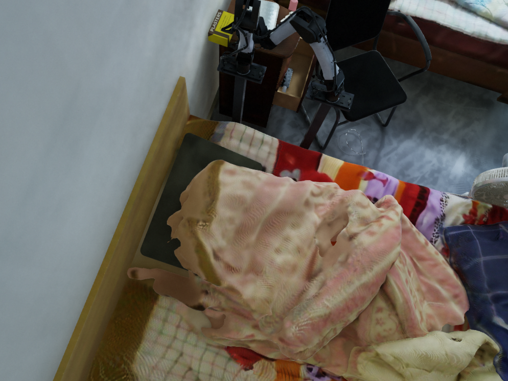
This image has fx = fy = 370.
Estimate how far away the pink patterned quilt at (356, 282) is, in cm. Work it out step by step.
Physical size ≈ 133.9 cm
Endpoints: (170, 235), (466, 311)
Apparent size = √((466 − 170)² + (311 − 235)²) = 306 px
Distance = focal length × physical size / apparent size = 370 × 133.9 / 306 = 161.9 cm
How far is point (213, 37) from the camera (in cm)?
182.5
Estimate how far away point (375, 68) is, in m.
2.29
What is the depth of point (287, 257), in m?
1.54
